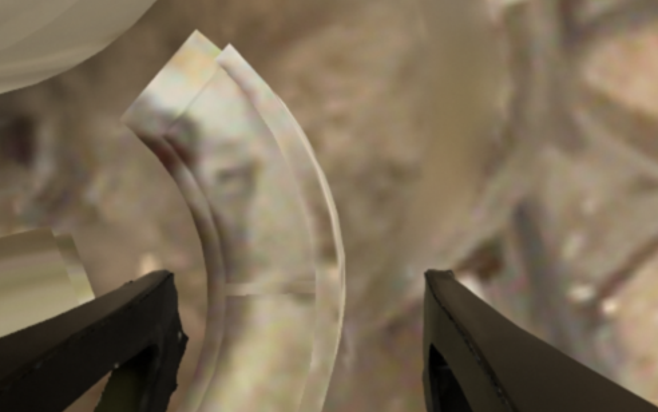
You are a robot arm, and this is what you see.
Is the beige half ring at (197, 107) less than 53 mm from the camera? (yes/no) -> no
Please report the distance between the lens and point (197, 150). [millimetres] Digits only. -> 108
Between the beige half ring at (197, 107) and point (286, 352), what's the distance? [millimetres] Digits only. -> 49
